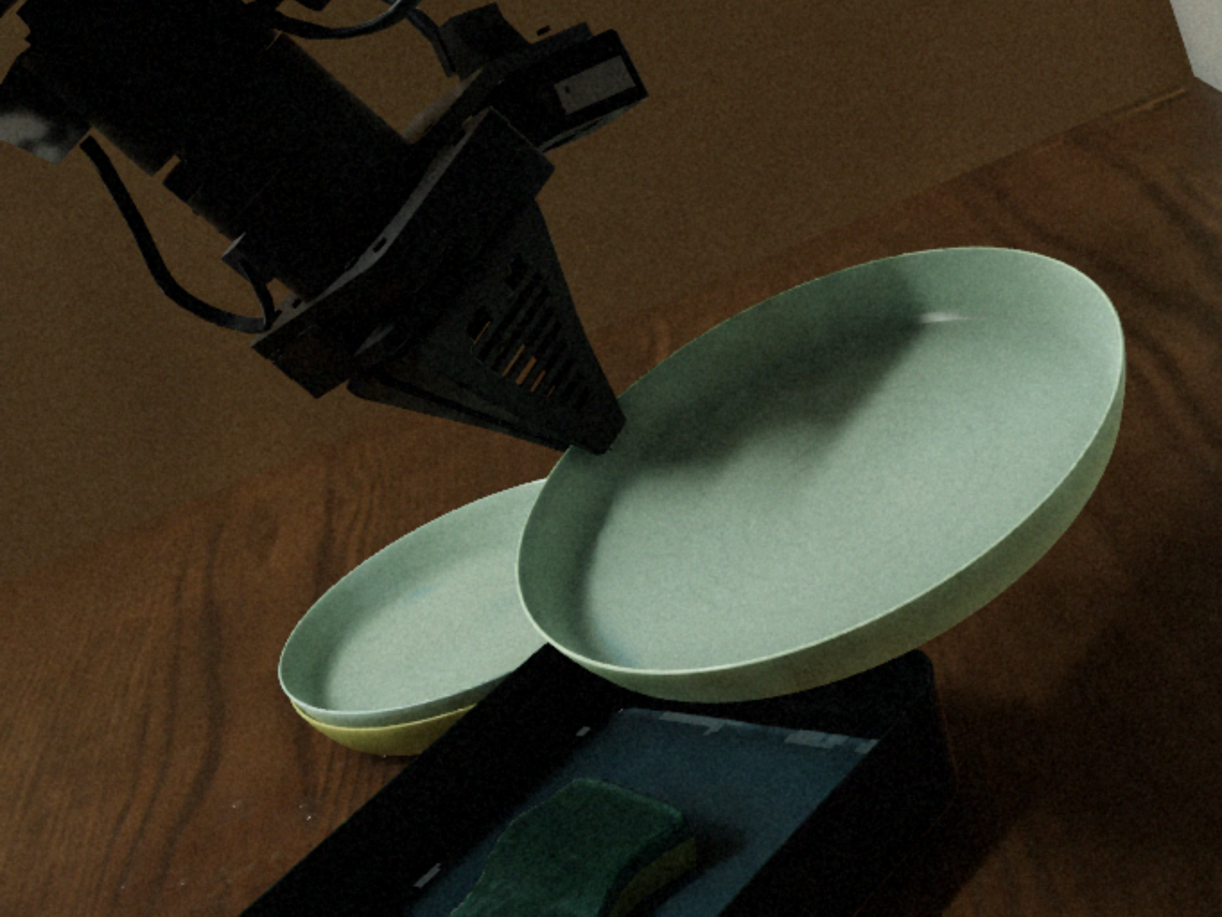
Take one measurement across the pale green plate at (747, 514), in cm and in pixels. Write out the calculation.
True size ≈ 18.3 cm
Edges: (535, 626), (1122, 332)
Size in the image = √((1122 - 535)² + (626 - 332)²) = 657 px
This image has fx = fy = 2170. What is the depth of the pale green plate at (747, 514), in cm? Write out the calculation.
Distance = focal length × true size / size in the image = 2170 × 18.3 / 657 = 60.4 cm
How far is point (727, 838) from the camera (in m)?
0.708
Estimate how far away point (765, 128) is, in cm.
122.9
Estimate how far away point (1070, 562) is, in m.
0.804
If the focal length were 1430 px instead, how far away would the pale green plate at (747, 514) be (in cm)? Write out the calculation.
Distance = focal length × true size / size in the image = 1430 × 18.3 / 657 = 39.8 cm
